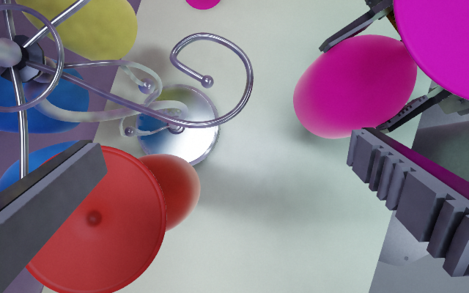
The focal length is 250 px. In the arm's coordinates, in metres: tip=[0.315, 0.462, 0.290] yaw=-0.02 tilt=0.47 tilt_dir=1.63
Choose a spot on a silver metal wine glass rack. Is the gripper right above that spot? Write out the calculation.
Silver metal wine glass rack: at (193, 114)
Spot straight below the gripper: (239, 155)
Offset right in the image ~ -0.074 m
Offset up in the image ~ 0.073 m
Image right, in the arm's axes = (cos(yaw), sin(yaw)) = (cos(-0.02), sin(-0.02)) = (1.000, -0.020)
Image up, in the arm's axes = (-sin(yaw), cos(yaw)) = (0.020, 1.000)
Move = offset right * image right + offset up * image up = -0.074 * (1.000, -0.020) + 0.073 * (0.020, 1.000) = (-0.073, 0.074) m
New position = tip + move = (0.315, 0.462) + (-0.073, 0.074) = (0.242, 0.536) m
Distance to move = sqrt((-0.073)**2 + 0.074**2) = 0.104 m
Lined up (within 0.02 m)? 0.104 >= 0.02, so no
